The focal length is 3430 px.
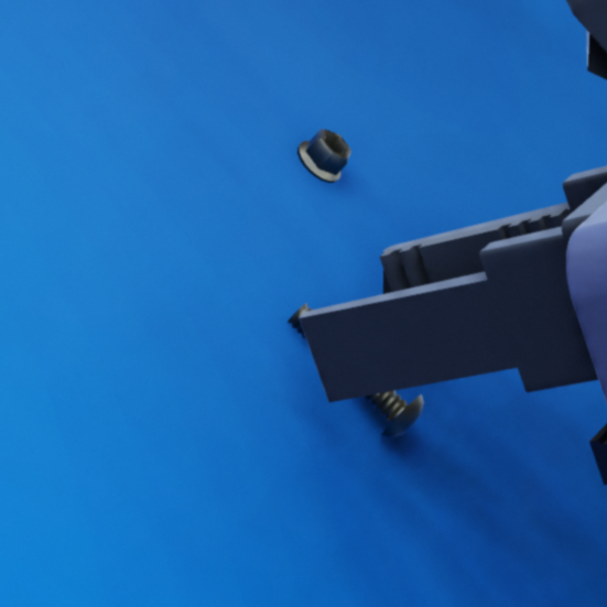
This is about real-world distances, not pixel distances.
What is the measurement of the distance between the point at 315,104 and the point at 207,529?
0.13 meters

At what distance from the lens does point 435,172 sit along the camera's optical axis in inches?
26.48

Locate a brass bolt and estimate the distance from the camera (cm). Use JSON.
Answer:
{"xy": [387, 404], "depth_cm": 60.1}

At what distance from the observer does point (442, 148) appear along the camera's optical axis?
0.68 metres

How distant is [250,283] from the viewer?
1.988ft

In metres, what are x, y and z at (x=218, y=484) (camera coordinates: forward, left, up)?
(0.565, 0.014, -0.030)

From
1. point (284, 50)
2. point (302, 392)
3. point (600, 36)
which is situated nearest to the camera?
point (600, 36)

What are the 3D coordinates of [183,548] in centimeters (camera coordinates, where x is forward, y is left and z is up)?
(55.1, 1.9, -3.9)

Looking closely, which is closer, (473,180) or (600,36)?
(600,36)

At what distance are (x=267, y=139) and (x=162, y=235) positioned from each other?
0.05 metres

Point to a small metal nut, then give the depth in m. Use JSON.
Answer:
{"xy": [333, 155], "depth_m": 0.641}

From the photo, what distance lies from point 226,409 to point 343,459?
0.082 ft

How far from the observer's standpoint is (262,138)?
2.100 feet

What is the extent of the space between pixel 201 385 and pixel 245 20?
0.364ft

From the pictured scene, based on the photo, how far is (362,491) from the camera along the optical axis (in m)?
0.59

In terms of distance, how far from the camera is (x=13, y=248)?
57.1cm

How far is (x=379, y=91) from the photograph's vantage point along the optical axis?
2.230 feet

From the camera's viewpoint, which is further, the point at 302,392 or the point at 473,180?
the point at 473,180

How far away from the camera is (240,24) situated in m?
0.66
